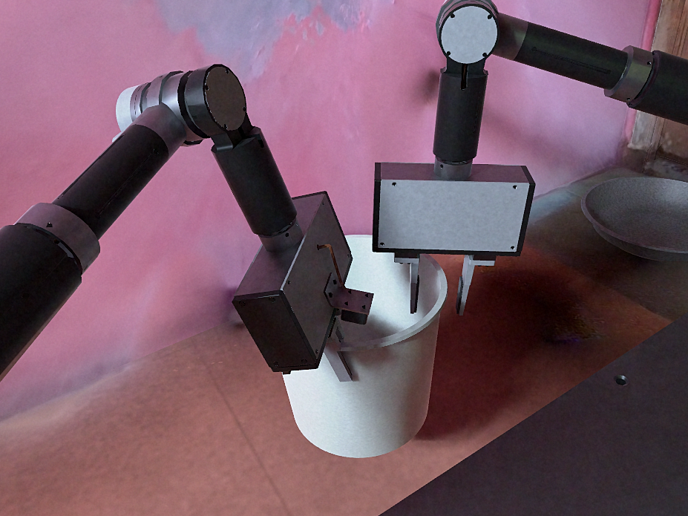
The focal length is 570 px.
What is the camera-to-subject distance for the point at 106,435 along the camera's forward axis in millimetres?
858

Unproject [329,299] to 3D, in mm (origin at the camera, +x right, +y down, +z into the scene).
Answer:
(-14, 37, 506)

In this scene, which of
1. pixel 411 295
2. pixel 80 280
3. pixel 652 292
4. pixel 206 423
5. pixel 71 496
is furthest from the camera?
pixel 652 292

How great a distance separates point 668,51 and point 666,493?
1.25m

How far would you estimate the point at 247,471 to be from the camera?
78.8cm

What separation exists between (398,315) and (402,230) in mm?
211

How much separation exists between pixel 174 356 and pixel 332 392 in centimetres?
48.7

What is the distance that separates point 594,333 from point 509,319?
0.14 metres

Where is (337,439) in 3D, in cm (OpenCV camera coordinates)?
(-0.8, 21.0, 65.5)

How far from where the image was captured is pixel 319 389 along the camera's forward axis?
1.993ft

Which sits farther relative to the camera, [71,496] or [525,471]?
[71,496]

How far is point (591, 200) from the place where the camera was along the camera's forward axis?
124.9cm

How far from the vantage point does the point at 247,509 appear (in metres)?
0.74

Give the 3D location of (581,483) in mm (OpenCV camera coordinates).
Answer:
(139, 132, 334)

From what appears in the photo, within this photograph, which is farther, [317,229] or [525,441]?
[317,229]

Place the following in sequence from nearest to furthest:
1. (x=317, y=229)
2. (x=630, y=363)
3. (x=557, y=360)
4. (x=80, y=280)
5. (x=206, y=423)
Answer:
(x=80, y=280) < (x=630, y=363) < (x=317, y=229) < (x=206, y=423) < (x=557, y=360)

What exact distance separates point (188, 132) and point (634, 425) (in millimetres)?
367

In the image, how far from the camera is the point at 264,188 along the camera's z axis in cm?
44.4

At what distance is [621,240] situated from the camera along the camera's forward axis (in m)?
1.11

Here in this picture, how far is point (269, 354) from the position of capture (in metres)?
0.47

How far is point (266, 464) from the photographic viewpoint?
796 mm

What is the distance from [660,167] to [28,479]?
146.6 centimetres
